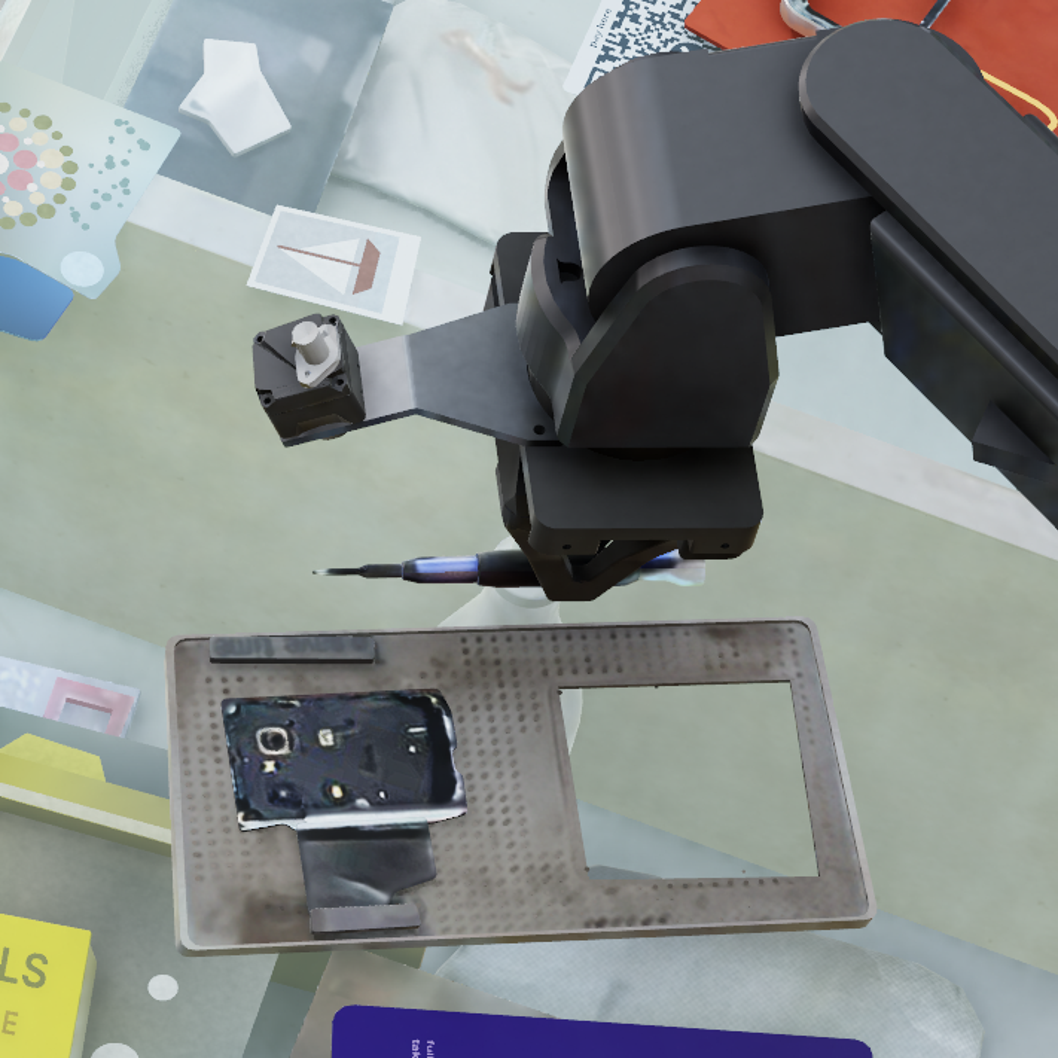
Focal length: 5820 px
Can u tell how long the grey perforated tray @ 508,683 is
Give it in meters. Round it. 0.2 m.
